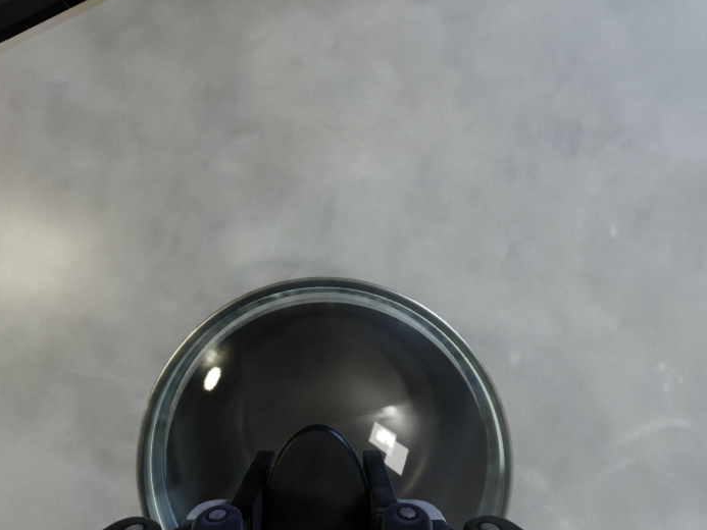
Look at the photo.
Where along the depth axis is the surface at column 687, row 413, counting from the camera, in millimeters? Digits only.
242
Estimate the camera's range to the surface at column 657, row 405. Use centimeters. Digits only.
24.3
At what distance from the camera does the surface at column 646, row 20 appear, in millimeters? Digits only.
296
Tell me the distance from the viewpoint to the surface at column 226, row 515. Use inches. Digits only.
2.9
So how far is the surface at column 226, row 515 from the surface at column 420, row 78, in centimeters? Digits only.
29.7
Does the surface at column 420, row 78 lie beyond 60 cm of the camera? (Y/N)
N
